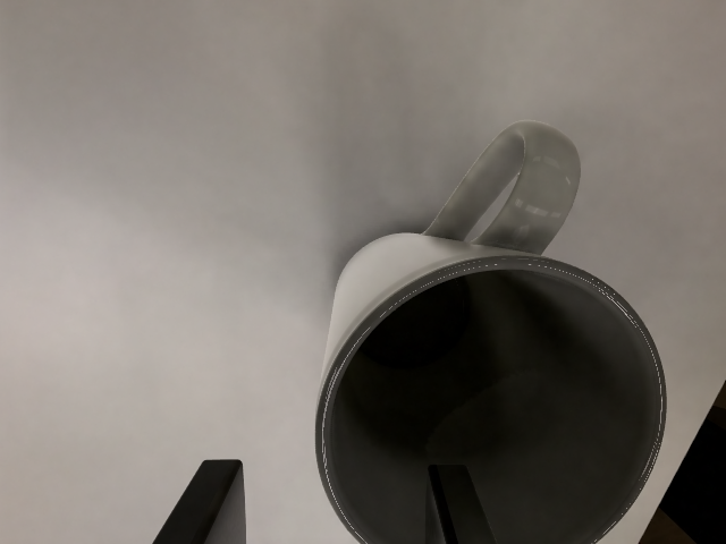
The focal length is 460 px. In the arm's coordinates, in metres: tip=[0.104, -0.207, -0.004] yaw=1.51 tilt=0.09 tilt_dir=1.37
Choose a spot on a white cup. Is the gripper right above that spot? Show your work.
White cup: pixel (473, 356)
Going straight down, the gripper lands at: (331, 437)
Error right in the image ≈ 0.065 m
Error up in the image ≈ -0.016 m, after correcting for the viewing angle (in raw pixels, the point is above the landing spot)
Image right, in the arm's axes = (cos(yaw), sin(yaw)) = (cos(1.51), sin(1.51)) = (0.061, 0.998)
Image up, in the arm's axes = (-sin(yaw), cos(yaw)) = (-0.998, 0.061)
Move = error right × image right + error up × image up = 0.065 × (0.061, 0.998) + (-0.016) × (-0.998, 0.061) = (0.020, 0.064) m
Target = tip + move = (0.104, -0.207) + (0.020, 0.064) = (0.124, -0.143) m
Distance to move = √(0.020² + 0.064²) = 0.067 m
Lined up (within 0.02 m)? 0.067 ≥ 0.02, so no
